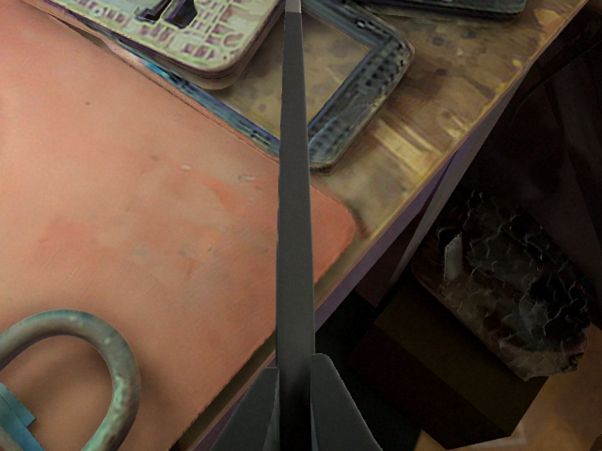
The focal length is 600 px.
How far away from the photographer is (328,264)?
179 mm

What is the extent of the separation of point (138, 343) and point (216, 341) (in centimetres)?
2.1

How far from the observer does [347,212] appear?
0.187 m

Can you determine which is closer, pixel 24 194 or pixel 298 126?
pixel 298 126

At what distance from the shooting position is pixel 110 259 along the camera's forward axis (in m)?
0.174

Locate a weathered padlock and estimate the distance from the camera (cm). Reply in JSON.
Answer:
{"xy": [119, 429], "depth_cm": 14.1}

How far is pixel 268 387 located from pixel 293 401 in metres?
0.010

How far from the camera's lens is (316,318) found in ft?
0.856

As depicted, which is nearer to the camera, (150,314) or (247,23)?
(150,314)

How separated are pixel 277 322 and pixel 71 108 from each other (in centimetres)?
11.9

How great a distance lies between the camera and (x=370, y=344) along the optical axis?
0.734 metres

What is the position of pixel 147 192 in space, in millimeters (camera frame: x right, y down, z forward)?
(-47, -10, 184)

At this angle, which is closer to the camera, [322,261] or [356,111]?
[322,261]

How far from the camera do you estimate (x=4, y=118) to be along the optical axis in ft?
0.624

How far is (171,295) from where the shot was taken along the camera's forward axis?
17.1 cm

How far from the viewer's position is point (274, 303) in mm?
173

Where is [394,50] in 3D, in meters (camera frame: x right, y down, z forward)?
(0.034, -0.063, 0.215)

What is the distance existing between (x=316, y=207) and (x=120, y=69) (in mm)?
82
